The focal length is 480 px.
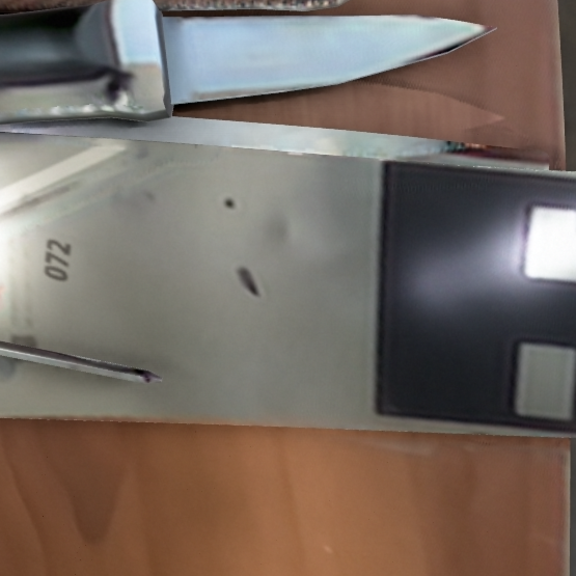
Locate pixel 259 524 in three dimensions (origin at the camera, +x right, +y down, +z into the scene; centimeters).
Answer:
(-0.7, 6.2, 11.9)

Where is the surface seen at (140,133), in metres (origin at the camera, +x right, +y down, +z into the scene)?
(-0.034, -0.034, 0.115)

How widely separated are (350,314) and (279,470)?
4.4 cm

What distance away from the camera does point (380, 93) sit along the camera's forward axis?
0.118 metres

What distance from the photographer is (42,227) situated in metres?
0.112

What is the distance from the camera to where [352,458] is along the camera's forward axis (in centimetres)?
11.9

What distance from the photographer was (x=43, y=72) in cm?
10.1

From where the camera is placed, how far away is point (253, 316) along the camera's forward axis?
11.3cm

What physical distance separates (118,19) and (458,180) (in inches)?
3.06

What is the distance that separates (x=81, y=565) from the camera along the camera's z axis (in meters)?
0.118

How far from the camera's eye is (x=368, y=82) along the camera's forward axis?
0.118 metres

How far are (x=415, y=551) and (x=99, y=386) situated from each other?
3.62 inches

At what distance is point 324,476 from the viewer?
0.119m

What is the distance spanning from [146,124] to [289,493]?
9.6 centimetres
